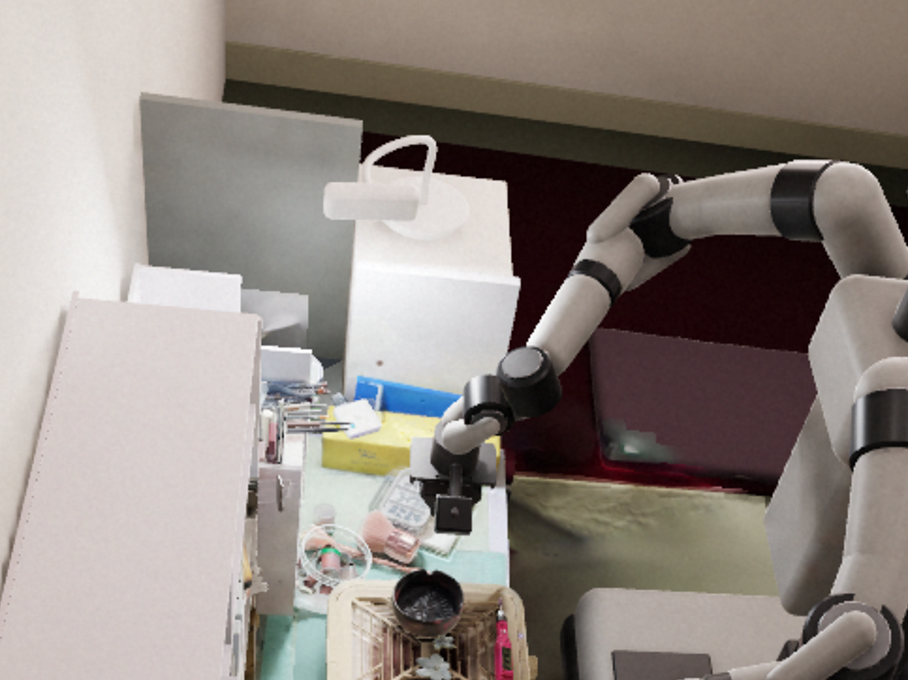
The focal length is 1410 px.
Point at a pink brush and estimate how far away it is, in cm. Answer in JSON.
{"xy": [401, 549], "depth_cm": 181.6}
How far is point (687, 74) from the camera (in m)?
3.216
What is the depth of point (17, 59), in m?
1.061
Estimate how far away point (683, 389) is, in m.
2.685
